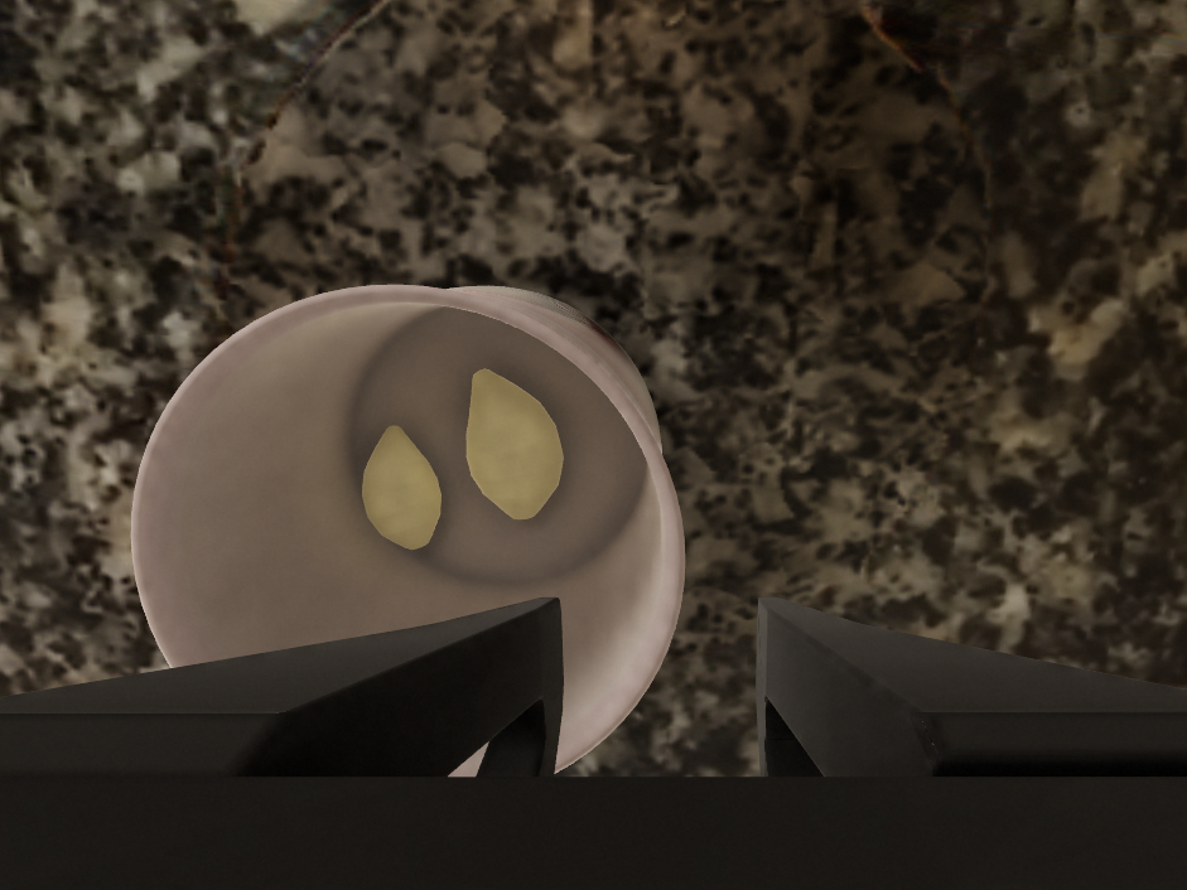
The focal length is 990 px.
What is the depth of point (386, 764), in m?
0.061
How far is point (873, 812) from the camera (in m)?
0.042
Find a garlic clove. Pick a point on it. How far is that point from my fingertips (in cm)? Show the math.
Where the fingertips would meet: pixel (659, 646), depth ≈ 12.4 cm
Garlic clove: pixel (532, 451), depth ≈ 24.0 cm
Ahead = object depth - fingertip depth = 24.0 - 12.4 = 11.6 cm
Right of the fingertips ≈ -3.5 cm
Down from the fingertips ≈ -1.7 cm
Straight-line distance = √(ahead² + right² + down²) = √(11.6² + (-3.5)² + (-1.7)²) = 12.2 cm
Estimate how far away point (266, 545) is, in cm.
21.4
